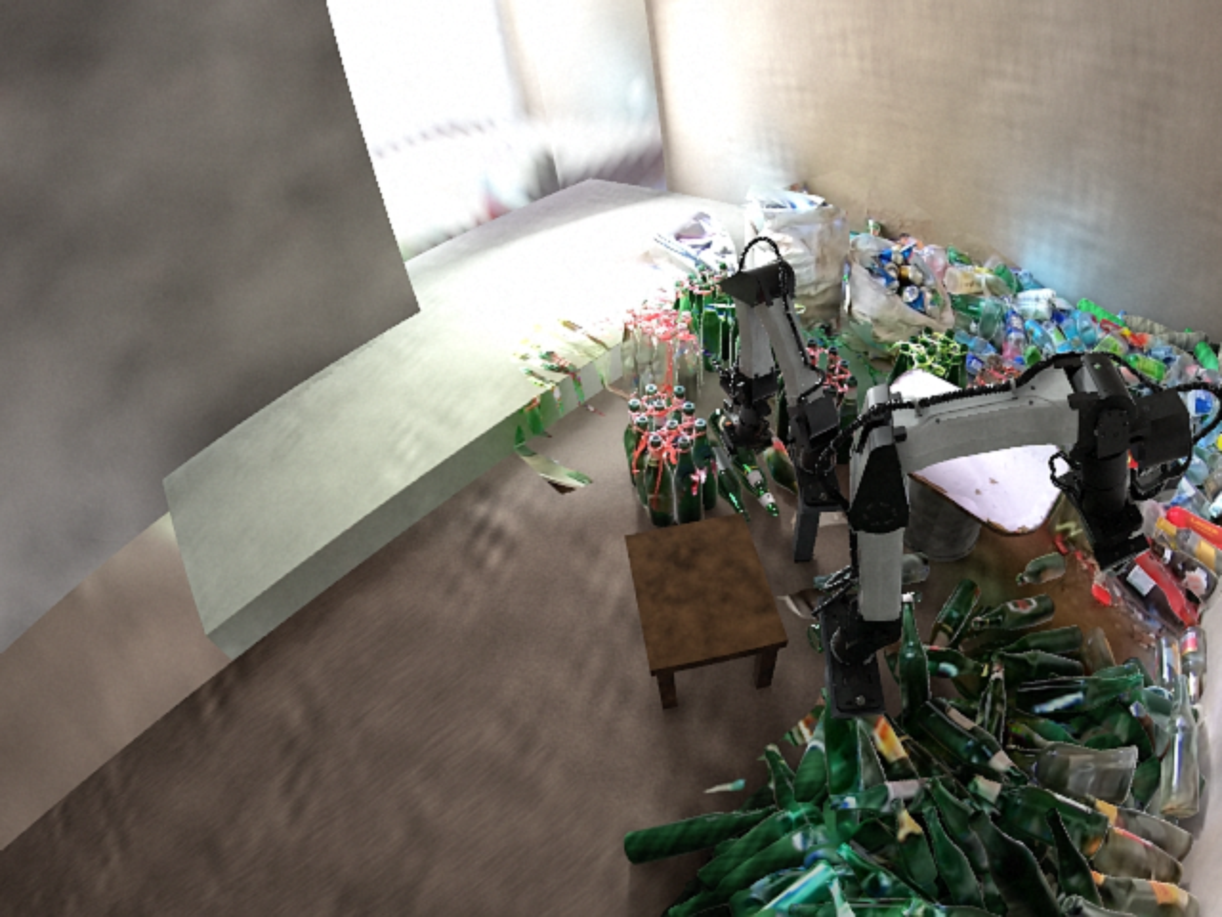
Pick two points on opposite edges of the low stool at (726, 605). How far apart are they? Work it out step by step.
True size ≈ 23.8 cm
Endpoints: (641, 623), (772, 596)
Apparent size = √((772 - 641)² + (623 - 596)²) = 134 px
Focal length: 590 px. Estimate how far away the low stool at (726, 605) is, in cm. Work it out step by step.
Distance = focal length · true size / apparent size = 590 · 23.8 / 134 = 104.8 cm
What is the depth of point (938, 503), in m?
1.140
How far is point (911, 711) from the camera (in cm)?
90.6
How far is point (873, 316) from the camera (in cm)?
168.9
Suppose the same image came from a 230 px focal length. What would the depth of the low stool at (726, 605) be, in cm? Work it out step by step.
Distance = focal length · true size / apparent size = 230 · 23.8 / 134 = 40.9 cm
